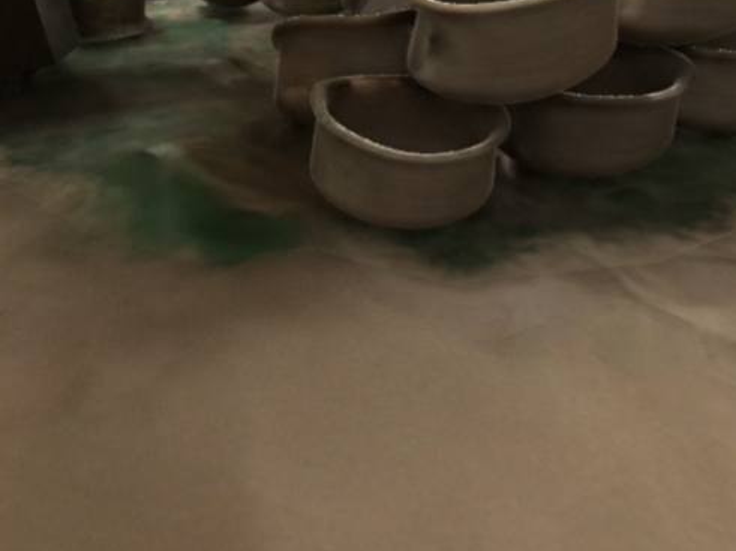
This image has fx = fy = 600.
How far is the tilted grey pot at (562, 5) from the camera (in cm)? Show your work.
True span ≈ 16.4 cm
Opposite edges: (416, 20), (617, 20)
Span in the image = 617 - 416 = 201 px
Distance from the camera = focal length · true span / span in the image = 600 · 16.4 / 201 = 49.0 cm
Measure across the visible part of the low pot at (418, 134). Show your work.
True span ≈ 17.0 cm
Opposite edges: (311, 151), (496, 151)
Span in the image = 496 - 311 = 185 px
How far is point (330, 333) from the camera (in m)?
0.471
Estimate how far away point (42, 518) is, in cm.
35.8
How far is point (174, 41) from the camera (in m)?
1.048
